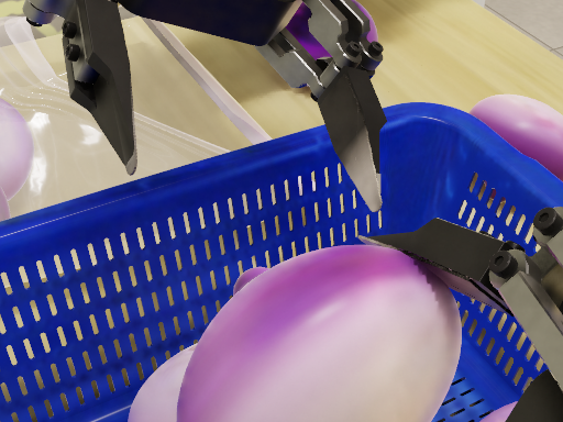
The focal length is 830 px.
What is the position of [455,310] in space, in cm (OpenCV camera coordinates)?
(4.5, 2.6, 21.4)

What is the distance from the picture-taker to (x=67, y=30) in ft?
0.840

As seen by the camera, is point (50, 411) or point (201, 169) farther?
point (50, 411)

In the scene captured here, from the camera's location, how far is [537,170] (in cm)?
38.7

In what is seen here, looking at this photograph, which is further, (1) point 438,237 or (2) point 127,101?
(2) point 127,101

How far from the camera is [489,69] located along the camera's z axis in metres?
0.662

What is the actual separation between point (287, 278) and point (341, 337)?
21 millimetres

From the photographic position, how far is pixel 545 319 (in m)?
0.157

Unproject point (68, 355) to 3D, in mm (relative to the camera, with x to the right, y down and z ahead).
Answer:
(-96, 65, 378)

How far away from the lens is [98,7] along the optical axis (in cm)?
25.6

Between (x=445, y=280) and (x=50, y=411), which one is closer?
(x=445, y=280)

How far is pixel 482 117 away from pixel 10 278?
0.973 feet

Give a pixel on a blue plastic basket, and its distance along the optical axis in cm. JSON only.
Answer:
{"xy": [418, 170], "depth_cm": 42.9}

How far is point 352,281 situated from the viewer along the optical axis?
0.194m

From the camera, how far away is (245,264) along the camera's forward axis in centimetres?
40.5

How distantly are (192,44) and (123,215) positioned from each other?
352mm

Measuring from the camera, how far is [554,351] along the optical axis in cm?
15.1

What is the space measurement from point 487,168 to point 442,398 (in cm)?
20.5
